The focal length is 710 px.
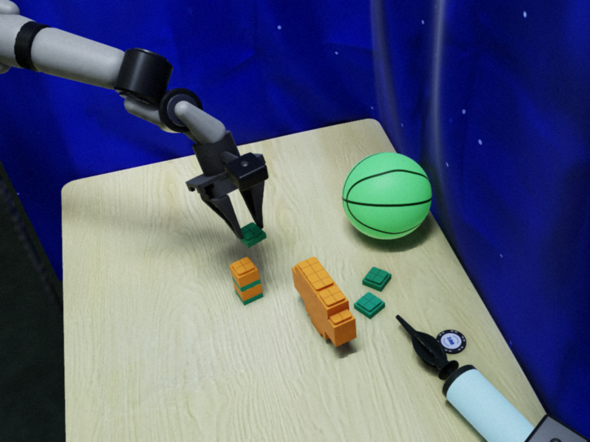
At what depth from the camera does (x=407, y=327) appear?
37.51 inches

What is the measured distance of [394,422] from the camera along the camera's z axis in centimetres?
87.4

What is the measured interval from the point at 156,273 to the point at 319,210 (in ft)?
0.944

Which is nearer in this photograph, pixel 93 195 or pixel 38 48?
pixel 38 48

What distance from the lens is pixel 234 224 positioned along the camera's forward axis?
982 millimetres

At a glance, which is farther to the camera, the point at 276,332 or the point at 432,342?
the point at 276,332

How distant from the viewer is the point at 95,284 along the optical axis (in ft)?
3.664

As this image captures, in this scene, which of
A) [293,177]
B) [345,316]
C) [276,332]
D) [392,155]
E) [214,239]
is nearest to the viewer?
[345,316]

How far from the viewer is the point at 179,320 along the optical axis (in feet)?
3.410

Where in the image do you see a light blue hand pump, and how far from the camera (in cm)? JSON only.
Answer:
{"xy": [477, 407], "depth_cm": 82.7}

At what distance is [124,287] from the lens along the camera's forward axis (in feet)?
3.623

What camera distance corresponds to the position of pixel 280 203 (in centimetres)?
121.9

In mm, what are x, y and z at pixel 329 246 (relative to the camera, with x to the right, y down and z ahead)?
(55, 40, 1126)

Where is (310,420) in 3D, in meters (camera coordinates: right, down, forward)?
(0.019, 0.250, 0.890)

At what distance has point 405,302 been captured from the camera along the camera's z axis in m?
1.020

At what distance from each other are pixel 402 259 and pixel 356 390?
0.248 m

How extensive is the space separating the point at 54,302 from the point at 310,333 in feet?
2.523

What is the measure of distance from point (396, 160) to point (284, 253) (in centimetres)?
22.9

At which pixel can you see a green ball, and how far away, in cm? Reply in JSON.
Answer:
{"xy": [372, 197], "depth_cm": 103.8}
